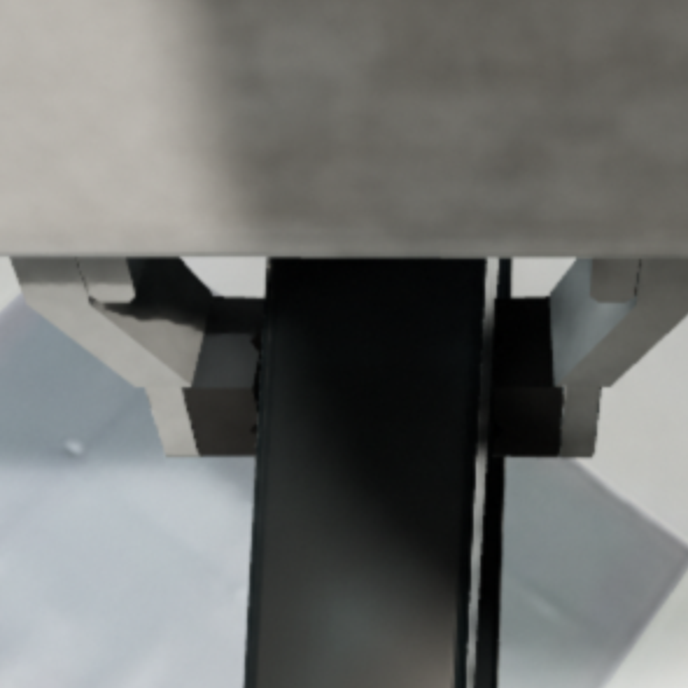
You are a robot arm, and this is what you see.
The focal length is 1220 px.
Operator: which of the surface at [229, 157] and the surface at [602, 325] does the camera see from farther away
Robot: surface at [602, 325]
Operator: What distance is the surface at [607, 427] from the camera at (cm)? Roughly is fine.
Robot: 30
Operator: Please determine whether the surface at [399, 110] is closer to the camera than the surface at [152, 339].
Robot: yes
